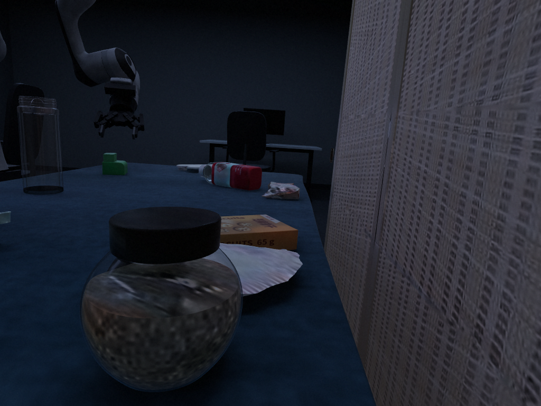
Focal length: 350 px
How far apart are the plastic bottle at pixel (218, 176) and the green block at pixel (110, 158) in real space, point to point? ~0.337 m
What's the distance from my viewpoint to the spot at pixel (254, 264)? ~0.340 m
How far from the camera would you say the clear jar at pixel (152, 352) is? ~0.177 m
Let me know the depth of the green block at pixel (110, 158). ~1.014 m
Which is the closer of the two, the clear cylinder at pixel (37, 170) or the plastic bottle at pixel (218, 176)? the clear cylinder
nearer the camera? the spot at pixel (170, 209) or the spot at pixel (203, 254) the spot at pixel (203, 254)
